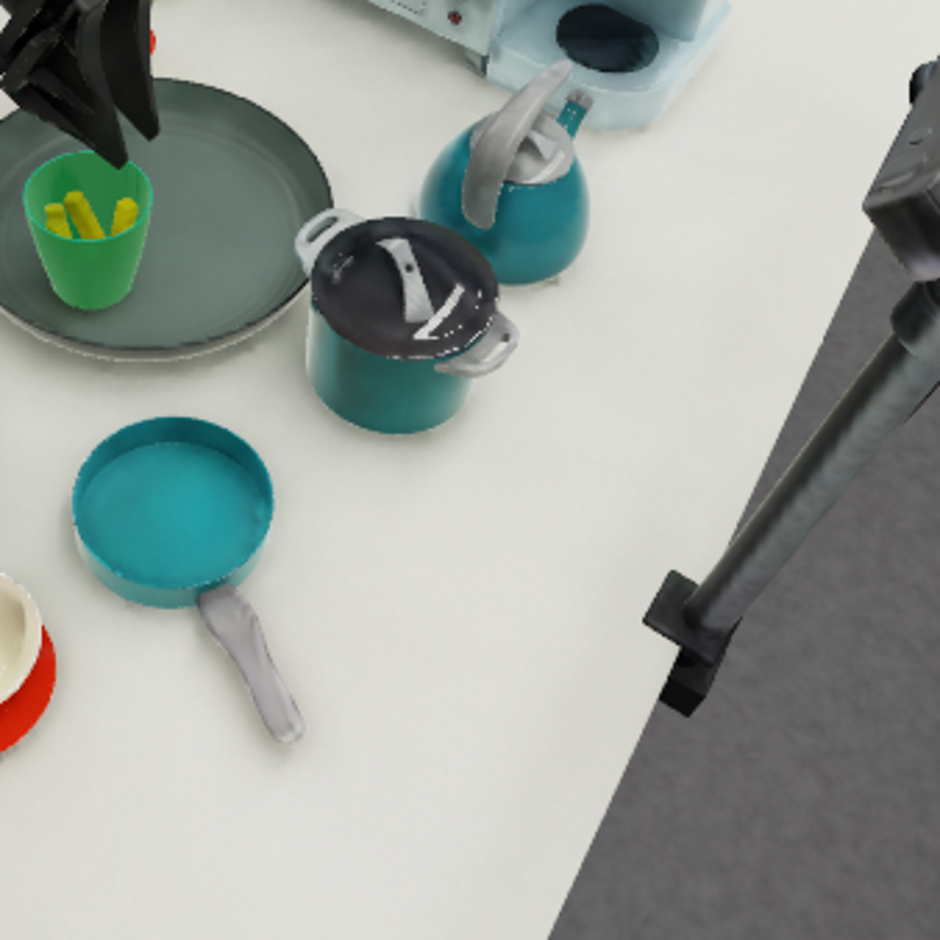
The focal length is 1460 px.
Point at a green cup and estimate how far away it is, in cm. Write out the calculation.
Position in the image: (107, 262)
Edge pixels: (28, 214), (144, 243)
Size in the image = √((144 − 28)² + (243 − 214)²) = 120 px
True size ≈ 7.8 cm
Depth = focal length × true size / size in the image = 1460 × 7.8 / 120 = 94.9 cm
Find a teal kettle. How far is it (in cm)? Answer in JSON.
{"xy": [451, 190], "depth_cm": 96.7}
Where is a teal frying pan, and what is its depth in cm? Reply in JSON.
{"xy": [184, 482], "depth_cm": 85.8}
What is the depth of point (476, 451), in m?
0.896
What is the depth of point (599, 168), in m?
1.074
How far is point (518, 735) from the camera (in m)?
0.777
